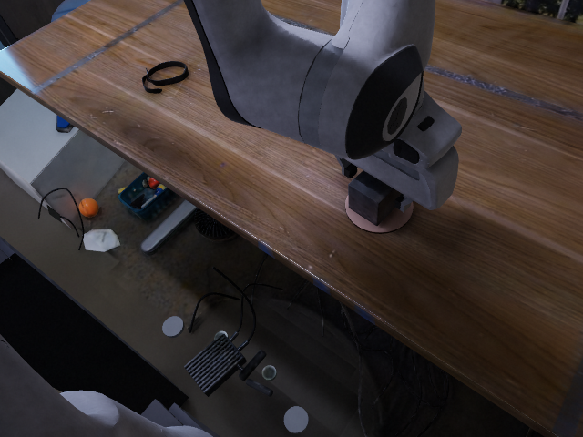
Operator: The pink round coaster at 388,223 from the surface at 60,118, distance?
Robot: 159.8cm
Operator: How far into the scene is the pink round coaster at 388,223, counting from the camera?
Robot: 61.0cm
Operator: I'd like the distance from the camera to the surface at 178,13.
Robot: 102.8cm
